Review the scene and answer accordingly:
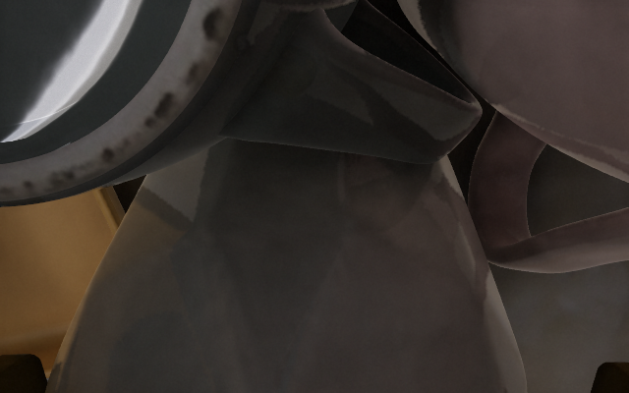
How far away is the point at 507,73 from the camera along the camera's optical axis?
69mm

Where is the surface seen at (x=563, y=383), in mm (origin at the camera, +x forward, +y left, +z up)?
(195, -86, -65)

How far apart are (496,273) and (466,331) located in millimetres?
107

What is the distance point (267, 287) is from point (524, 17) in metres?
0.041

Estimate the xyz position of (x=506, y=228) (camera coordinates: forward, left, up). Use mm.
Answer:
(134, -46, -8)

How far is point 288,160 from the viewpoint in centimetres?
9.2

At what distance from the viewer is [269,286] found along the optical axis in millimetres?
67

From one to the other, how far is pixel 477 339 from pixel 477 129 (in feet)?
0.293

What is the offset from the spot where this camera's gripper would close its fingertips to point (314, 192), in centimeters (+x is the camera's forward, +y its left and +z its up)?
(-1.3, 0.1, 3.3)

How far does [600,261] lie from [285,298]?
0.059 metres

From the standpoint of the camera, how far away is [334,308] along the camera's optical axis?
0.066m

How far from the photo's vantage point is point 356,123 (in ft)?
0.231

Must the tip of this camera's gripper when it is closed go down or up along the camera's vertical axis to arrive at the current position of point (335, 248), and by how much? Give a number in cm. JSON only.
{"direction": "up", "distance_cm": 2.5}

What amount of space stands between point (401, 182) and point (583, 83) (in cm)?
4.4

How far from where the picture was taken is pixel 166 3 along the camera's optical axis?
1.62 inches

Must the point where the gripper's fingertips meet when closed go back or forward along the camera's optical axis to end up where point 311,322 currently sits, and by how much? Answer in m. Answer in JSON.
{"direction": "back", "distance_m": 0.033}

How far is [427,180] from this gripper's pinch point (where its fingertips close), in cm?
4.1

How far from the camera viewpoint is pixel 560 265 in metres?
0.103

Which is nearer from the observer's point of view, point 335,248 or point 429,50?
point 335,248

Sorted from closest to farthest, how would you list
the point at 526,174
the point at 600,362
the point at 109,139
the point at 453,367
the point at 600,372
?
the point at 109,139 → the point at 453,367 → the point at 600,372 → the point at 526,174 → the point at 600,362

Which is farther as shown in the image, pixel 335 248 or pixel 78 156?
pixel 335 248

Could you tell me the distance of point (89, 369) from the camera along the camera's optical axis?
7.0 cm

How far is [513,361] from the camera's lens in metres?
0.083

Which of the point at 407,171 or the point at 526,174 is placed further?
the point at 526,174

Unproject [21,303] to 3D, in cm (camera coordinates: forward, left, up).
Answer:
(17.9, 9.3, -3.4)

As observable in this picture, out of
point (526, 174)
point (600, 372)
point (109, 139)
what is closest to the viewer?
point (109, 139)
